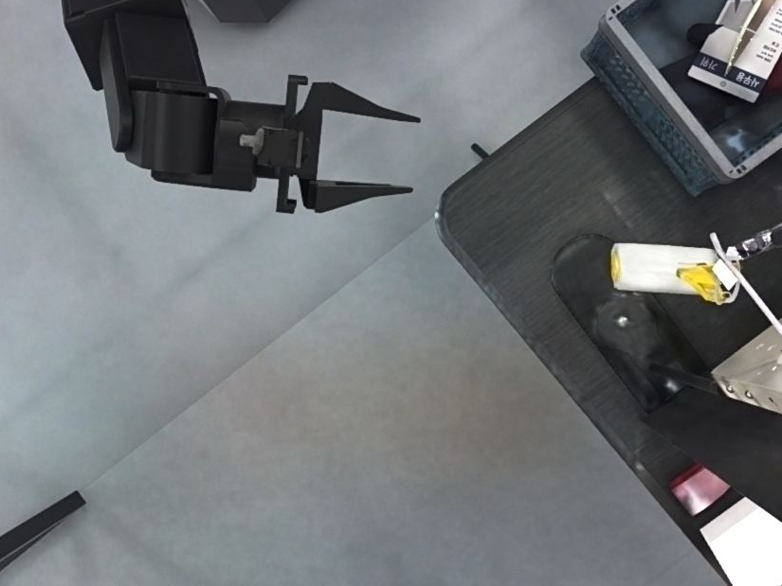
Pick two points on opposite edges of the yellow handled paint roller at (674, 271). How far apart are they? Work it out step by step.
Physical size ≈ 4.0 cm
Edges: (671, 293), (679, 246)
Apparent size = √((679 - 671)² + (293 - 246)²) = 48 px
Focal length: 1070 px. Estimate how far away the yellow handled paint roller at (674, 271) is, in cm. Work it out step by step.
Depth = focal length × physical size / apparent size = 1070 × 4.0 / 48 = 89.2 cm
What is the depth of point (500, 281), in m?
1.152
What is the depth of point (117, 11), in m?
0.937
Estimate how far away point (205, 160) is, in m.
0.807
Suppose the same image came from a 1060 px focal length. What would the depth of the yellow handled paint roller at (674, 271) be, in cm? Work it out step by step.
Depth = focal length × physical size / apparent size = 1060 × 4.0 / 48 = 88.3 cm
